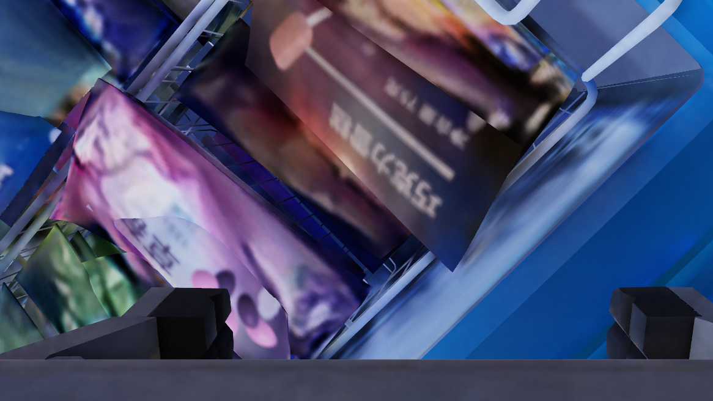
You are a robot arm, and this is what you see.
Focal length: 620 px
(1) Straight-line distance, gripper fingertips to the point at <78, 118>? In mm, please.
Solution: 354
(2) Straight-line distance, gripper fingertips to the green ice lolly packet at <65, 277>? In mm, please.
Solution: 331
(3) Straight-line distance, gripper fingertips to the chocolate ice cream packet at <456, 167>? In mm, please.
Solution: 195
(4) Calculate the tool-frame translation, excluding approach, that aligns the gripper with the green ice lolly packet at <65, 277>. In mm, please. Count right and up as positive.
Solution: [-207, -82]
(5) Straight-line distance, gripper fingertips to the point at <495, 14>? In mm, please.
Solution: 144
